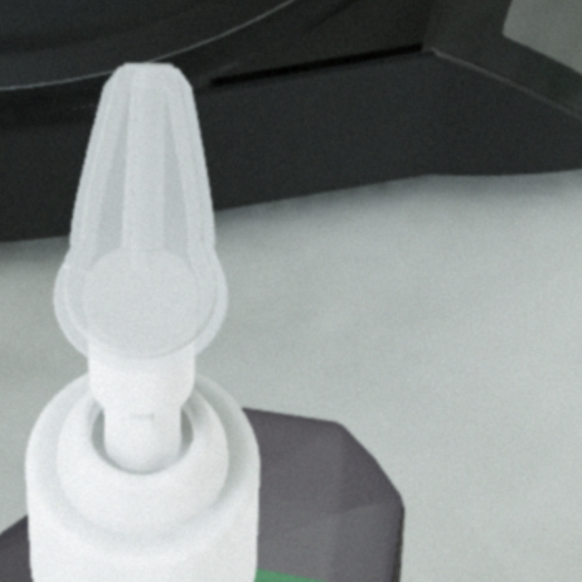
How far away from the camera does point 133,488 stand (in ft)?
1.95

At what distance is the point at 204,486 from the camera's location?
1.960ft

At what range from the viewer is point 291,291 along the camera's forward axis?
0.77 m

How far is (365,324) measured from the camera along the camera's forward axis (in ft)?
2.53

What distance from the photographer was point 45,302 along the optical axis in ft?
2.53

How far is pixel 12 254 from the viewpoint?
77.6 centimetres

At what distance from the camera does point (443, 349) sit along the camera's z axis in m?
0.77

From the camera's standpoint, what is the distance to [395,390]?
76.6 centimetres

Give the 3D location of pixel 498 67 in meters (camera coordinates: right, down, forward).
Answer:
(0.031, -0.033, 0.751)

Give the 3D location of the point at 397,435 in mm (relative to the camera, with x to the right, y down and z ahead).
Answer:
(16, 22, 762)

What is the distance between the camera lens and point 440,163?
77.2cm

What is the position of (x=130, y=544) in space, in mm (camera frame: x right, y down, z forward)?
(-19, 30, 598)
